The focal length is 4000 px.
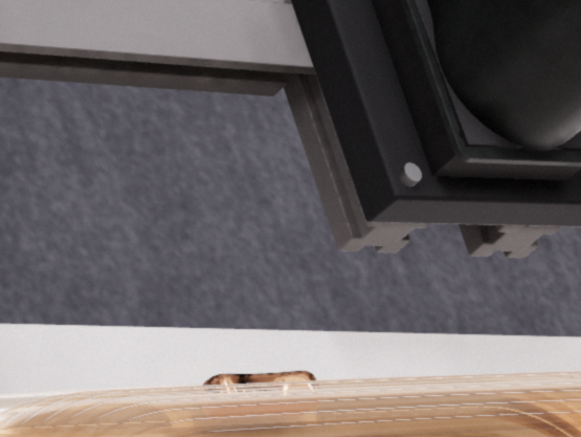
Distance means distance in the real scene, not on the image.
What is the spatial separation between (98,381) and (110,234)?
1.127m

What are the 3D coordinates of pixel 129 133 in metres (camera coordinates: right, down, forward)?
(-0.108, -0.057, 2.681)

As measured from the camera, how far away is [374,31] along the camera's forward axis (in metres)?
1.566

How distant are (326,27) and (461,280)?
1244 millimetres

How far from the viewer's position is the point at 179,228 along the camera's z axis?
2.661 metres

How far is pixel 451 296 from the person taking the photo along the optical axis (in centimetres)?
278.0

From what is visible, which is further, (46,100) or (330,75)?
(46,100)

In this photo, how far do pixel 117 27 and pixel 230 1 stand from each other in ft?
0.204

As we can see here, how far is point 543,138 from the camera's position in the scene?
1.543 meters

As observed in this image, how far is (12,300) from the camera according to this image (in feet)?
8.341

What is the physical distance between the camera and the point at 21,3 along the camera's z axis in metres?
1.492

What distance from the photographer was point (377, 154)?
5.036 ft

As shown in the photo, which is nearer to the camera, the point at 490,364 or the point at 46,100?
the point at 490,364

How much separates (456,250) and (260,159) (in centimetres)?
16.6

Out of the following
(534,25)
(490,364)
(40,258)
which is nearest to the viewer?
(534,25)

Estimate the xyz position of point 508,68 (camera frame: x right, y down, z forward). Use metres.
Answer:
(0.083, -0.057, 1.519)

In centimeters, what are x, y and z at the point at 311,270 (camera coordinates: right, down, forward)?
(1.4, 3.6, 271.3)

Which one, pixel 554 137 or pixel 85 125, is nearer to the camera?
pixel 554 137

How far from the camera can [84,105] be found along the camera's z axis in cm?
267.0

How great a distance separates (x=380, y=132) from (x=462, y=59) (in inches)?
1.67

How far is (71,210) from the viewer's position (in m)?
2.613

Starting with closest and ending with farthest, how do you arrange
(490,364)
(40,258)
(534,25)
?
(534,25) → (490,364) → (40,258)

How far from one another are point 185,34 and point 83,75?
0.042 m
